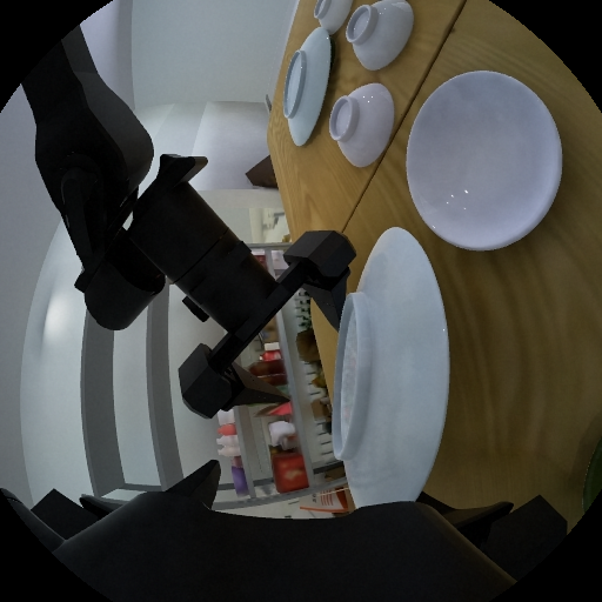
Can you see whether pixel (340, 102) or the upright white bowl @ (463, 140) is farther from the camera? pixel (340, 102)
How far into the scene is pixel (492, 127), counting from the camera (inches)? 3.0 inches
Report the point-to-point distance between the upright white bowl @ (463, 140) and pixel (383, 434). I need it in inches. 6.2 inches
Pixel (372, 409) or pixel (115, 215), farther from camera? pixel (115, 215)
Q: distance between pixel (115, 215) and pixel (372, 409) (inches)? 8.0 inches
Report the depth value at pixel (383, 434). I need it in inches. 3.4 inches
